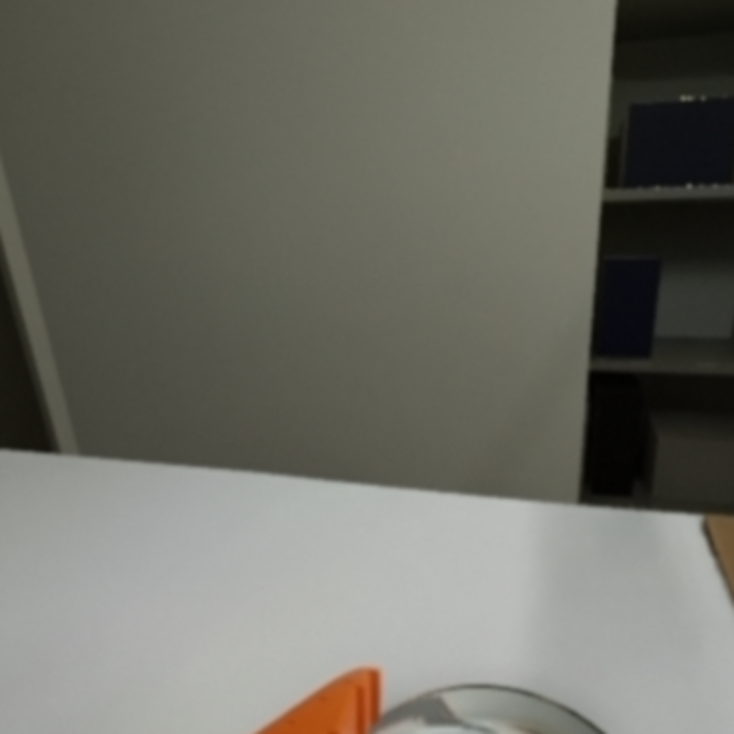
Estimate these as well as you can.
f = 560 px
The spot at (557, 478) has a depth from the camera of 71.4 cm.
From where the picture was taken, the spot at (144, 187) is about 78.2 cm away.
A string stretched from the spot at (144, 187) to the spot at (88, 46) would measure 15.6 cm.
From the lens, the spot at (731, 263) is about 164.3 cm away.
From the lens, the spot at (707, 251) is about 166.2 cm away.
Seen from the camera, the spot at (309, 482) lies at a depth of 31.4 cm.
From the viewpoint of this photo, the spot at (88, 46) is 76.0 cm away.
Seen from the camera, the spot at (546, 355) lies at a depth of 68.5 cm.
